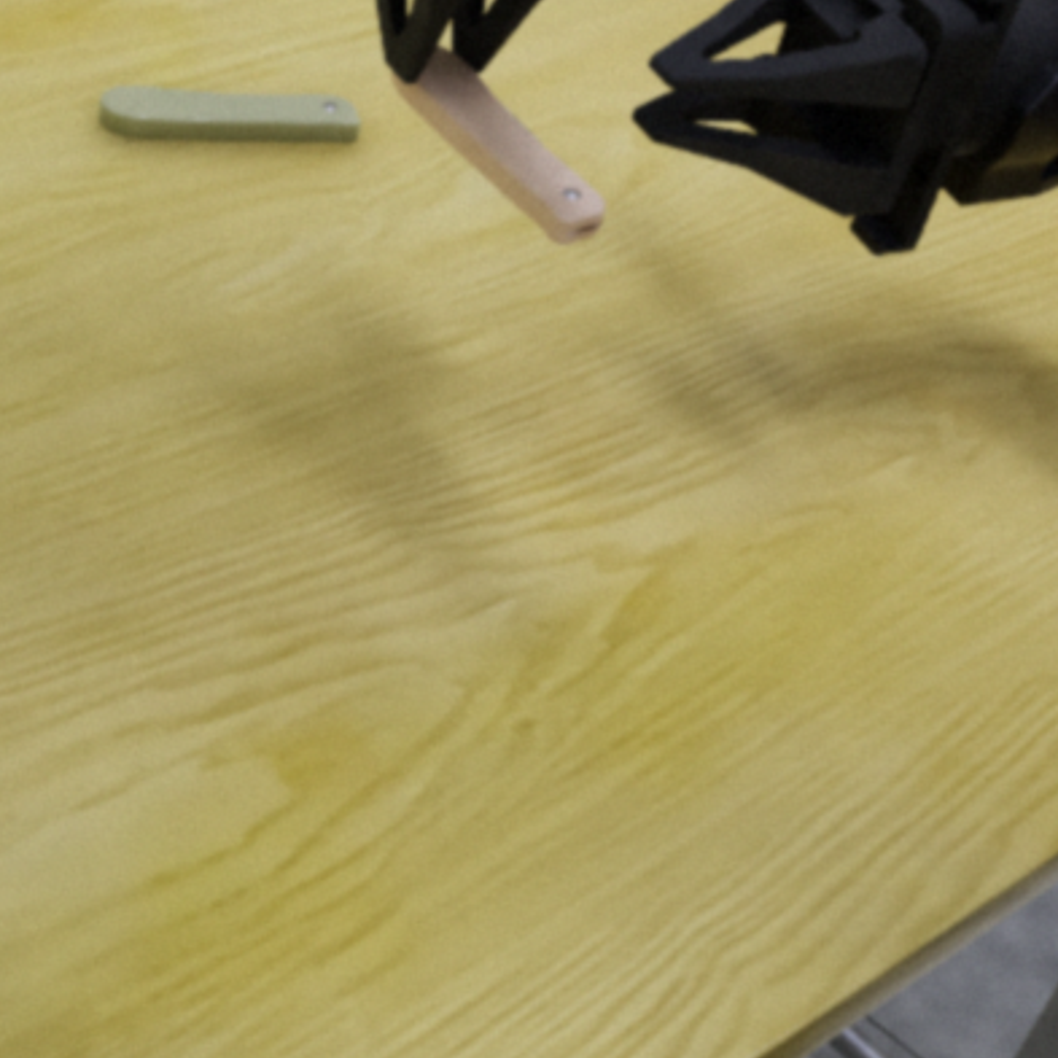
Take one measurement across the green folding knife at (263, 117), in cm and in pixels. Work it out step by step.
True size ≈ 10.2 cm
Edge pixels: (96, 110), (360, 122)
Apparent size = √((360 − 96)² + (122 − 110)²) = 264 px
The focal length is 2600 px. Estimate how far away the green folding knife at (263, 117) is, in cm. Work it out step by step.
Distance = focal length × true size ÷ apparent size = 2600 × 10.2 ÷ 264 = 100.5 cm
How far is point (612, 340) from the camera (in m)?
0.942
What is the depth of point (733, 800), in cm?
78.6
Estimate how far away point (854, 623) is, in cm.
85.3
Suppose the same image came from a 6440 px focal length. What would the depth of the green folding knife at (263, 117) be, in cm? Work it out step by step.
Distance = focal length × true size ÷ apparent size = 6440 × 10.2 ÷ 264 = 248.8 cm
